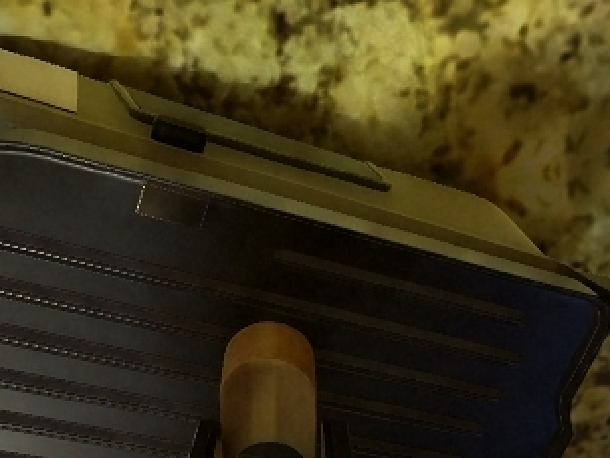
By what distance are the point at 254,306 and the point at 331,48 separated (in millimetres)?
114

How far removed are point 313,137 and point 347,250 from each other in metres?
0.087

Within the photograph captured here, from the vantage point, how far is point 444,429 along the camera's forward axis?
0.248m

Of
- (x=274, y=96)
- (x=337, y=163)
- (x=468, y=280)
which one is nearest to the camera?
(x=468, y=280)

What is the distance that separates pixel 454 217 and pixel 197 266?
98mm

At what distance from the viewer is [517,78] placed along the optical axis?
0.299 metres

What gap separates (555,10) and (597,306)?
119 millimetres

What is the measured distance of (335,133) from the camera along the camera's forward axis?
0.296m

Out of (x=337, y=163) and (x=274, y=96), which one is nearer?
(x=337, y=163)

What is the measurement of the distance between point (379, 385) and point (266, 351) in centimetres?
6.6

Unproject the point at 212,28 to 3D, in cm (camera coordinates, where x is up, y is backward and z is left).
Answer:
(7.3, -27.5, 3.4)

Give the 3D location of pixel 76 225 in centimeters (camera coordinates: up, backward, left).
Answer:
(0.1, -20.3, 6.2)

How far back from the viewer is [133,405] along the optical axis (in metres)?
0.224

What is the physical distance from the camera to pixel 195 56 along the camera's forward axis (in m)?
0.278

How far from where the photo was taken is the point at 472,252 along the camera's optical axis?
23.6 centimetres

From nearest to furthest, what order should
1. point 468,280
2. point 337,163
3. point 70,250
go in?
point 70,250
point 468,280
point 337,163

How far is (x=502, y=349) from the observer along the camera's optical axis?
243 millimetres

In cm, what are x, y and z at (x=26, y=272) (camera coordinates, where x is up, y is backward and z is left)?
(-1.2, -20.5, 7.6)

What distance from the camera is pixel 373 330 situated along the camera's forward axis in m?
0.229

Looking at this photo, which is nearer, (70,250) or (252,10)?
(70,250)

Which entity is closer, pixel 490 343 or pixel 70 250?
pixel 70 250

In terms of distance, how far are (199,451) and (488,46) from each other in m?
0.190

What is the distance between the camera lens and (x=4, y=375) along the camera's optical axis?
21.4cm
